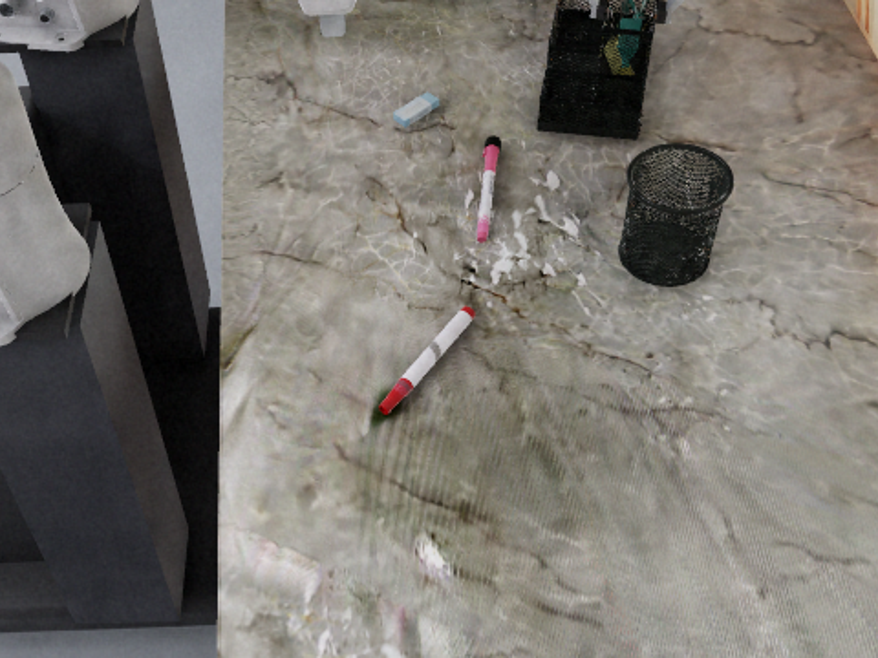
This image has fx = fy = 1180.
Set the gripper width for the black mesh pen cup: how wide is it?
7.8 cm

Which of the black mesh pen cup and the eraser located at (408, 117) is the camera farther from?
the eraser

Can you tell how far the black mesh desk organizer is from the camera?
125.8 cm

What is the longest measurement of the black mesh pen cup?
12.8 cm

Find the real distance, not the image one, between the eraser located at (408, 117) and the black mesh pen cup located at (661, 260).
32.2 cm

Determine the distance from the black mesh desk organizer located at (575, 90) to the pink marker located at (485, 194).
19.6 cm

